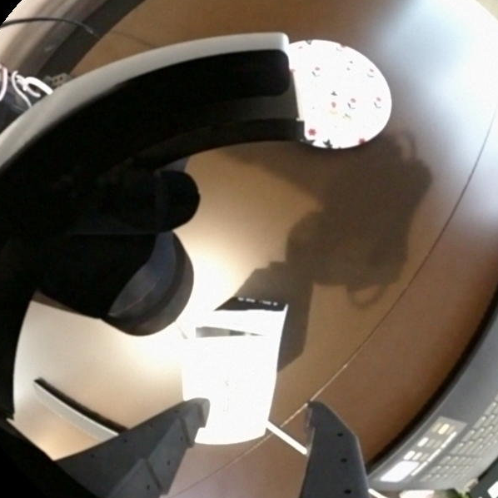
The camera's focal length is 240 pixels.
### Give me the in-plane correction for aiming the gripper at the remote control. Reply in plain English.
The offset is 17.0 centimetres to the left and 12.6 centimetres down.

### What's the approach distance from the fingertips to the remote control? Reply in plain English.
The remote control is 7.0 centimetres ahead.

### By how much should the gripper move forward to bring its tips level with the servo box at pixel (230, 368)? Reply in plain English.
The servo box at pixel (230, 368) is 1.4 centimetres ahead.

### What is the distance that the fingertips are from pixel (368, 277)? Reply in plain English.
Pixel (368, 277) is 11.4 centimetres away.

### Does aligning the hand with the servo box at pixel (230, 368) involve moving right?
No.

